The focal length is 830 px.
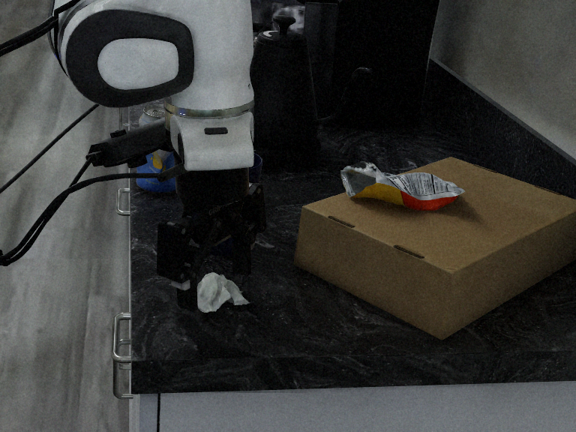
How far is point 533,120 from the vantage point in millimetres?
1295

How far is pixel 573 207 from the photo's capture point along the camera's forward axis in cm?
105.3

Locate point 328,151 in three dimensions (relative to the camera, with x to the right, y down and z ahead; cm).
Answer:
(6.8, -11.1, 141.6)

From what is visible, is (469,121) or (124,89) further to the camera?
(469,121)

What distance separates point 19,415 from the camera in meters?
2.041

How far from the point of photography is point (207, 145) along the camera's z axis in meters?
0.745

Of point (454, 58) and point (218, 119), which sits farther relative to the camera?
point (454, 58)

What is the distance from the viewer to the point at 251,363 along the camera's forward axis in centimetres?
82.4

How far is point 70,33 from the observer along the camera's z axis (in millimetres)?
712

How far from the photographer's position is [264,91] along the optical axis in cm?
128.5

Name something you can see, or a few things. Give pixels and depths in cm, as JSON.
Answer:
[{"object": "white crumpled paper", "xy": [215, 295], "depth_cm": 88.6}, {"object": "black cable", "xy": [17, 175], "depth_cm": 147.1}, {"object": "kettle lid", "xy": [263, 37], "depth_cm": 128.1}, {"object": "black electric kettle", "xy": [271, 74], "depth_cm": 127.8}]

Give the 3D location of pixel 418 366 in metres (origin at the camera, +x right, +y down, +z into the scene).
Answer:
(0.136, 0.156, 0.862)

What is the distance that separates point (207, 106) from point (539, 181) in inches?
26.00

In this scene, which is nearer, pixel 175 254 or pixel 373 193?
pixel 175 254

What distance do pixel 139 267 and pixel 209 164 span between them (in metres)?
0.274

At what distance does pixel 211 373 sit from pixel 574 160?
0.633m

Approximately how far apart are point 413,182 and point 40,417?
1393 millimetres

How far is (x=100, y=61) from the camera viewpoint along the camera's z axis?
2.320 feet
